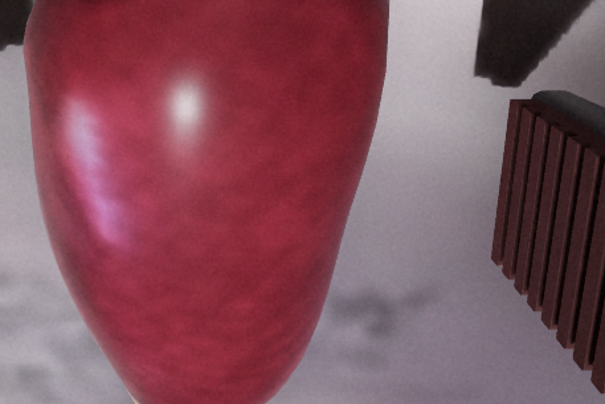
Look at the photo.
Does the hand's line of travel pass the spot at pixel (424, 29) at a distance of 50 mm or less?
yes
